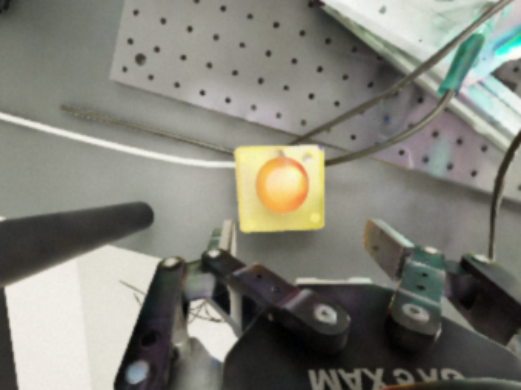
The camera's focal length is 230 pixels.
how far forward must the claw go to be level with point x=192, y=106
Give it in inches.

4.4 inches

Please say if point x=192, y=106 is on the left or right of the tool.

left

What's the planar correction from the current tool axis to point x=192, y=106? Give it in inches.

3.5 inches left, 3.1 inches up

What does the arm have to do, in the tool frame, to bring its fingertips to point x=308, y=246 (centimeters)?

3.1 centimeters right, 6.1 centimeters down, 6.9 centimeters forward

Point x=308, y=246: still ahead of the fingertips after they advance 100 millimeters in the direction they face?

no

